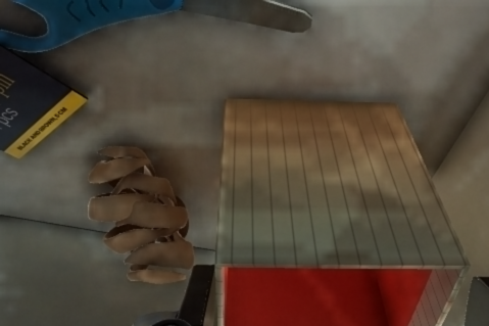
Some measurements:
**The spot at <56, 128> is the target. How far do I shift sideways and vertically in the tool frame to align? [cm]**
11.4 cm left, 4.6 cm up

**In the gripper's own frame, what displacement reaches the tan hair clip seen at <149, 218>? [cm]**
7.2 cm left, 1.2 cm up, 2.8 cm forward

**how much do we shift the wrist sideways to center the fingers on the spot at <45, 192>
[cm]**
12.9 cm left

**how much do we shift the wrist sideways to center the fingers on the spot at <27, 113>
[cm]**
12.1 cm left

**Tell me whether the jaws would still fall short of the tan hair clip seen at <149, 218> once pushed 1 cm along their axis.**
Yes

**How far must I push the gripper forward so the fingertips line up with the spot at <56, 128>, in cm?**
4.8 cm

